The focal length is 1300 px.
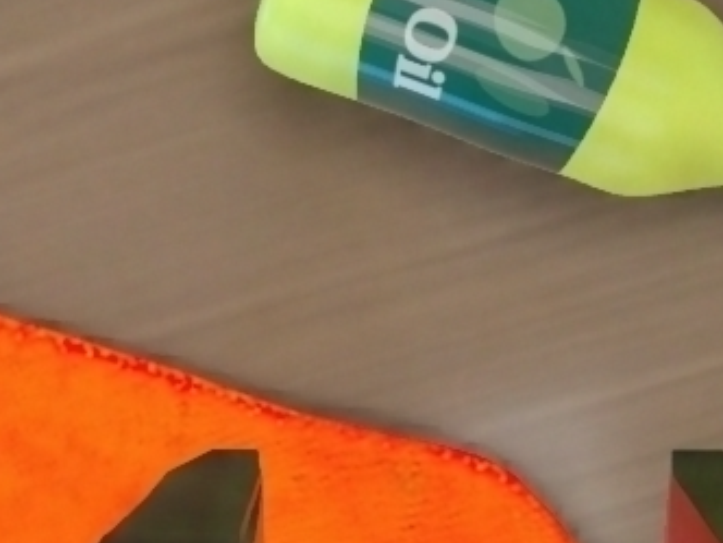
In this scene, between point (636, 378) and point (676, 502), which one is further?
point (636, 378)

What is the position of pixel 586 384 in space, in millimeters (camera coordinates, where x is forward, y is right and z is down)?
(235, 41, 20)

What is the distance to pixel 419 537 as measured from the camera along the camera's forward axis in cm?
23.6

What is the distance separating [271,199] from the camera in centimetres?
22.9

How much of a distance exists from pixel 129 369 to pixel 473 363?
6.1 centimetres

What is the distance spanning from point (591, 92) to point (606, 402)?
0.216ft

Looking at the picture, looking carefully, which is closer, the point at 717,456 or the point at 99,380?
the point at 717,456

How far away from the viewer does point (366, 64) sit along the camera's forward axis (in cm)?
19.6

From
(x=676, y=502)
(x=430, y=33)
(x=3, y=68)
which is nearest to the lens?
(x=676, y=502)

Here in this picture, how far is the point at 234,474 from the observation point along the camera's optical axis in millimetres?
163

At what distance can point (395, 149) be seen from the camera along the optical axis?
22.8 cm

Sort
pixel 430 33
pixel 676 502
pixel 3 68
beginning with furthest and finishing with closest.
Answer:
pixel 3 68, pixel 430 33, pixel 676 502

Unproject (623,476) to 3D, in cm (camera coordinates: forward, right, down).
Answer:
(23.7, 4.8, 3.7)

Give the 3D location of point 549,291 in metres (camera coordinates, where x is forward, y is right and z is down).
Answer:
(0.232, 0.033, 0.004)

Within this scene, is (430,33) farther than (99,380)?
No

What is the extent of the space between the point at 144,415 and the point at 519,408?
6.7 centimetres

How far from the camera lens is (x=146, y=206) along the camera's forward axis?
0.229 meters

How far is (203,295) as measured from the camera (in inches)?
9.11

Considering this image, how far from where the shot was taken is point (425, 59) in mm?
194

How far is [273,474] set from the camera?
23.3 cm

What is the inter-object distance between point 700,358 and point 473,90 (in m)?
0.073

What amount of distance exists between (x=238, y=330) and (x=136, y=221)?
0.026 meters
